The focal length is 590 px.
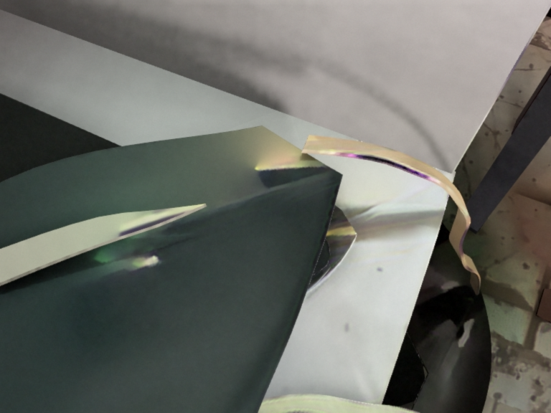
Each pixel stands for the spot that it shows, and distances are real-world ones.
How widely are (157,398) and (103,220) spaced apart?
4.0cm

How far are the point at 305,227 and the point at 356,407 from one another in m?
0.06

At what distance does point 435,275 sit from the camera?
47.2 cm

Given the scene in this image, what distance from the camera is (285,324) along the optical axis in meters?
0.13

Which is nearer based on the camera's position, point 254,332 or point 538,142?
point 254,332

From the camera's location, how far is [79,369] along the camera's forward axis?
0.417 ft

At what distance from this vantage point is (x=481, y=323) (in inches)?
18.61

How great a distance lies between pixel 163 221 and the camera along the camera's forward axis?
0.13 m

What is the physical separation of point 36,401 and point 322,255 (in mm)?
84

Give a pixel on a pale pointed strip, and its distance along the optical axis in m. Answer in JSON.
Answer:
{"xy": [46, 251], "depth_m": 0.131}

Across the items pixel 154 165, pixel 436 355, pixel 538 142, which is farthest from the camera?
pixel 538 142

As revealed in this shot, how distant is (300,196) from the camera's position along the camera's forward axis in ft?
0.51

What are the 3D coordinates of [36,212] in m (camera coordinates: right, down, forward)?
(-0.060, 0.002, 0.149)

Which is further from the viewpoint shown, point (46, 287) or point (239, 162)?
point (239, 162)

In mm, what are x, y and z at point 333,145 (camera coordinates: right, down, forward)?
(16, -17, 165)

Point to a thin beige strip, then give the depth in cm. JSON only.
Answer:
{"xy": [403, 160], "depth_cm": 17.3}

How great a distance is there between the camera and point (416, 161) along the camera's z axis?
0.18 meters

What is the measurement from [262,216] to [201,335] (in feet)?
0.12

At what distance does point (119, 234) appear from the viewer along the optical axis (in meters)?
0.13
